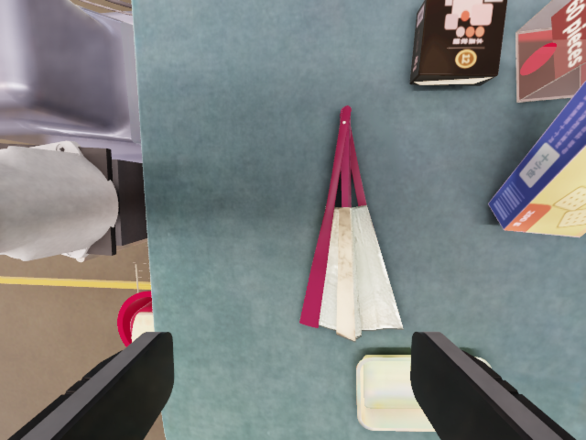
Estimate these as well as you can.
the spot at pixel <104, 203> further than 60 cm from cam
No
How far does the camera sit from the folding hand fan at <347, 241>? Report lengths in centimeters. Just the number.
32
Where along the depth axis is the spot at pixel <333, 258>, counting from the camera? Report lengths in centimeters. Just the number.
33
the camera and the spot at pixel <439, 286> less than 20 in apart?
Yes
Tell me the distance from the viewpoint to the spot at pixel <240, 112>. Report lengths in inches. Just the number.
13
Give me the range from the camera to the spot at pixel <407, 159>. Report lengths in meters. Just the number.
0.32
